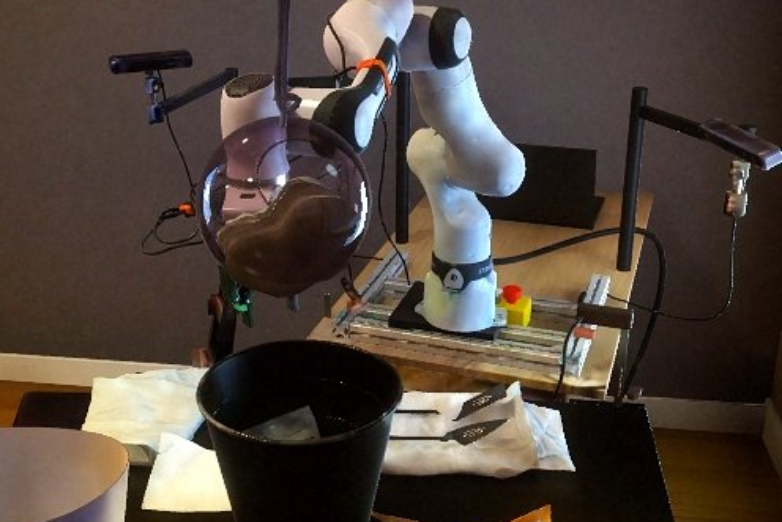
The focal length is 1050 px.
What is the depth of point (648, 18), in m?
2.780
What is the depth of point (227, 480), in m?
1.411
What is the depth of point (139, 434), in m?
1.767
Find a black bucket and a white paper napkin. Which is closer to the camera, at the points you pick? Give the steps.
Black bucket: pixel (292, 497), depth ≈ 135.6 cm
White paper napkin: pixel (197, 483), depth ≈ 169.0 cm
Depths: 135.6 < 169.0
Closer to the camera: black bucket
